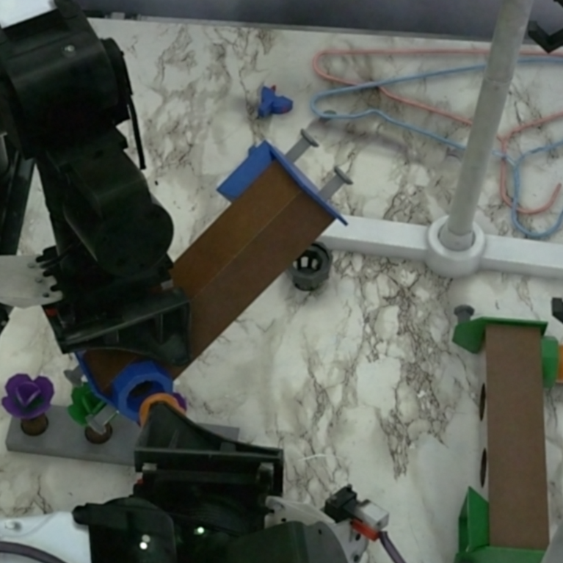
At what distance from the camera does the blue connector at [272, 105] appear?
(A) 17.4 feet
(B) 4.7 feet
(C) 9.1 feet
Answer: B
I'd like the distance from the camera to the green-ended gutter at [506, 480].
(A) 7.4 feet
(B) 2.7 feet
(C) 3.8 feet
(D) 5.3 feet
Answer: C
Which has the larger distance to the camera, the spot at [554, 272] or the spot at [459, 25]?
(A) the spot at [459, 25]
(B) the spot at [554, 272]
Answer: A
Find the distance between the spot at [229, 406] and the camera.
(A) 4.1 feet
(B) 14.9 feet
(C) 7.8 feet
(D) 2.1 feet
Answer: A
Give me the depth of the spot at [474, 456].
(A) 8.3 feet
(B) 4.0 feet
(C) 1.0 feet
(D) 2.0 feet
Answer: B
